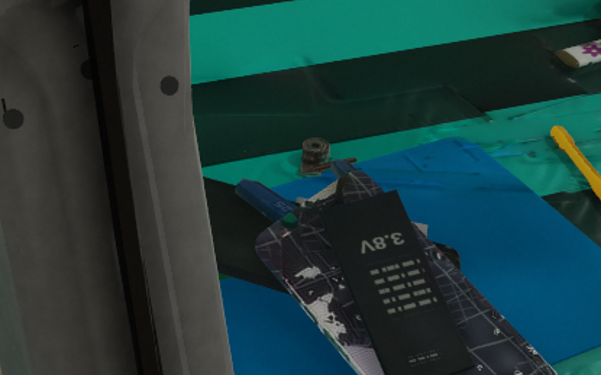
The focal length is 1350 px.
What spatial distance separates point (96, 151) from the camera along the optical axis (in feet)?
0.925

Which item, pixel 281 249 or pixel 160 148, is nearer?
pixel 160 148

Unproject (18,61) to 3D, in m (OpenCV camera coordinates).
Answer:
(-0.056, -0.025, 0.273)

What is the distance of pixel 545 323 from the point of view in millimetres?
683

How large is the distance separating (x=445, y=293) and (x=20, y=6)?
409 millimetres

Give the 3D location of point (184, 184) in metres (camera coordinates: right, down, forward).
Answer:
(-0.025, -0.001, 0.294)

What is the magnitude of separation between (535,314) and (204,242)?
41.7 cm

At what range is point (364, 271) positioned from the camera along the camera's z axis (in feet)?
2.121

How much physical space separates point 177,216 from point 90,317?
2.9cm

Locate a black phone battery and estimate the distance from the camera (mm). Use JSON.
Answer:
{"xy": [397, 284], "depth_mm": 644}

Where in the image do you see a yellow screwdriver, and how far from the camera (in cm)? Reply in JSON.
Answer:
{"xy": [564, 139], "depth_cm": 81.4}

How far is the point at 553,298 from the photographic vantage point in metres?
0.700

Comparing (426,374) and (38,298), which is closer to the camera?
(38,298)

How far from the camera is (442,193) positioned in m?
0.774

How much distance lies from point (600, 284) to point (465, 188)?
10.5 cm

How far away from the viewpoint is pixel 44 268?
284 mm

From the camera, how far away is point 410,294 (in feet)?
2.102

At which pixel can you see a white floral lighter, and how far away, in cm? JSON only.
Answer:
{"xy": [584, 52], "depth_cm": 90.5}

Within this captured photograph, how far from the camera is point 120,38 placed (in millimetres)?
280

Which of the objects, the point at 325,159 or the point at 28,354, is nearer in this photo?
the point at 28,354
